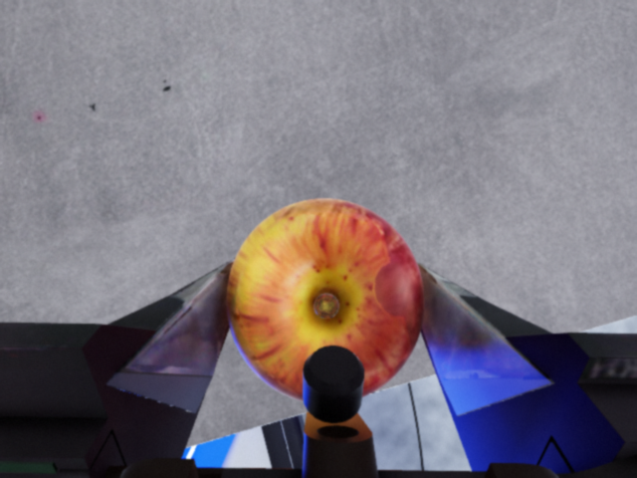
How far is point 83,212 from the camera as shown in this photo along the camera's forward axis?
0.783ft

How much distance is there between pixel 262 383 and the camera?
23.7cm

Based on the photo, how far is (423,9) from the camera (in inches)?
9.49

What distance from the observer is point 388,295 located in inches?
4.23

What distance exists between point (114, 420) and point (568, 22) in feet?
1.093

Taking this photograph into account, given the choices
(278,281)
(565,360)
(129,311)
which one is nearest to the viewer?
(565,360)

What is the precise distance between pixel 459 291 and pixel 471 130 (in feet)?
0.561

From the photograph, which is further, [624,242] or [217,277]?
[624,242]

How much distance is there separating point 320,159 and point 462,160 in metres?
0.098

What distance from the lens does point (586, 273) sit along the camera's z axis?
9.37 inches

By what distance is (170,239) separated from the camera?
0.238 metres

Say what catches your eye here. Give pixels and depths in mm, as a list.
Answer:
- apple [342, 274]: 111 mm

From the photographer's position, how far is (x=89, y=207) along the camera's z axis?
0.239m

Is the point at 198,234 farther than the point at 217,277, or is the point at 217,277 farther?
the point at 198,234

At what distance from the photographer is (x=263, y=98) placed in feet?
0.788

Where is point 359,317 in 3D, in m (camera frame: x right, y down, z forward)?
(0.013, 0.025, 0.109)

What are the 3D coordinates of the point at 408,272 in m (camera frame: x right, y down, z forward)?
(0.029, 0.011, 0.111)

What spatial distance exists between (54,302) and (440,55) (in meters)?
0.317
